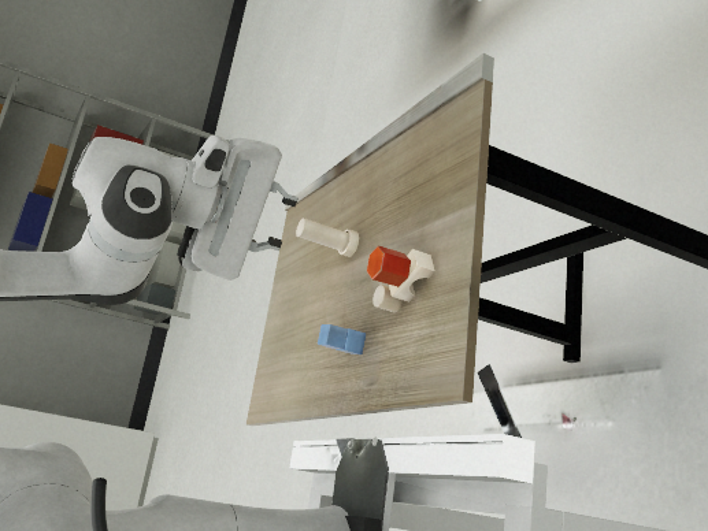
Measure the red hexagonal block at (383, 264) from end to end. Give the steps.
Physical size ≈ 5.2 cm
Edges: (368, 260), (409, 272)
Size in the image = sqrt((409 - 368)^2 + (272 - 260)^2) = 43 px
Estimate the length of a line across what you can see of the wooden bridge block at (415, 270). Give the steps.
Physical size ≈ 6.8 cm
Edges: (399, 299), (426, 253)
Size in the image = sqrt((426 - 399)^2 + (299 - 253)^2) = 53 px
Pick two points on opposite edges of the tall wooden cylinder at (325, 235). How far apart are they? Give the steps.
Physical size ≈ 8.2 cm
Edges: (297, 226), (349, 243)
Size in the image = sqrt((349 - 297)^2 + (243 - 226)^2) = 55 px
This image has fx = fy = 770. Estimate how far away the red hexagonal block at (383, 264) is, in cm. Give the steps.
Distance from the camera = focal length * physical size / size in the image = 770 * 5.2 / 43 = 93.1 cm
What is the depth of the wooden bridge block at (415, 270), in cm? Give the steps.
Distance from the camera = focal length * physical size / size in the image = 770 * 6.8 / 53 = 98.8 cm
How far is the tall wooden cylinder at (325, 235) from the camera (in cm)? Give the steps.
Distance from the camera = focal length * physical size / size in the image = 770 * 8.2 / 55 = 114.8 cm
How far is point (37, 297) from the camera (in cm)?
95.5
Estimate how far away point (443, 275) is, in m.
0.925
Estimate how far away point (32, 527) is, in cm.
71.2
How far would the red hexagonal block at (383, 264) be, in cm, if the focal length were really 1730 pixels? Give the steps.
Distance from the camera = focal length * physical size / size in the image = 1730 * 5.2 / 43 = 209.2 cm
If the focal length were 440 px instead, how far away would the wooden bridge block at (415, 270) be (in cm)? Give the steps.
Distance from the camera = focal length * physical size / size in the image = 440 * 6.8 / 53 = 56.5 cm
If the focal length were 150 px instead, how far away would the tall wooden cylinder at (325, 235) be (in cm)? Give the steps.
Distance from the camera = focal length * physical size / size in the image = 150 * 8.2 / 55 = 22.4 cm
